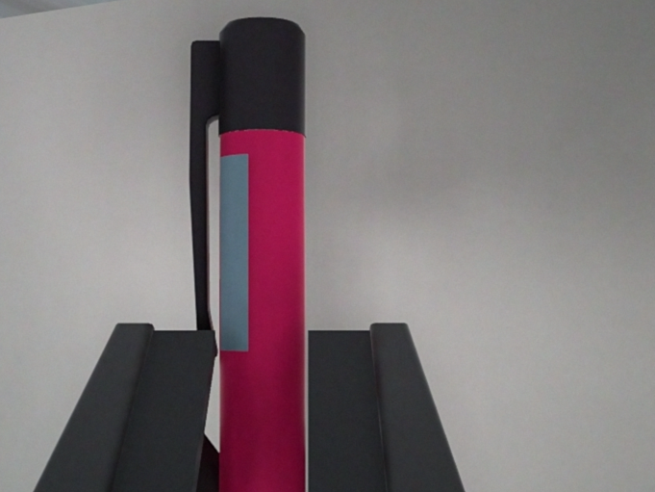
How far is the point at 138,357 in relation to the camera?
0.122 metres

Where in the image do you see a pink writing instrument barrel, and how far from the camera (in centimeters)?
(252, 286), 13.1 centimeters

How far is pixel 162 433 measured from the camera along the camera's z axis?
0.110 metres

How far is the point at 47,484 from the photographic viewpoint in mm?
101

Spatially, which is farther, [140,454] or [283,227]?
[283,227]

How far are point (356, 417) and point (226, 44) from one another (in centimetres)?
5.1

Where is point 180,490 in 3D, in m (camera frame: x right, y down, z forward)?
(-0.014, 0.023, 0.102)

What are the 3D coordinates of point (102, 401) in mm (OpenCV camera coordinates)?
(-24, 17, 114)

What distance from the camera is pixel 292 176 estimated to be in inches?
5.27

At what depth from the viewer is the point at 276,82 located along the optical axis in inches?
5.23

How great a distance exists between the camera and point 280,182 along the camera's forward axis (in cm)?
13.3

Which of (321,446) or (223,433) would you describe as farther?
(223,433)

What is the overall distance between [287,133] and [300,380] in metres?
0.031

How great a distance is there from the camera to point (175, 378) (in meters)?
0.120

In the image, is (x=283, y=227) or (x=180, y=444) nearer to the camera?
(x=180, y=444)

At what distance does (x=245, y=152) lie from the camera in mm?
132

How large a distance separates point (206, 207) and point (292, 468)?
34mm
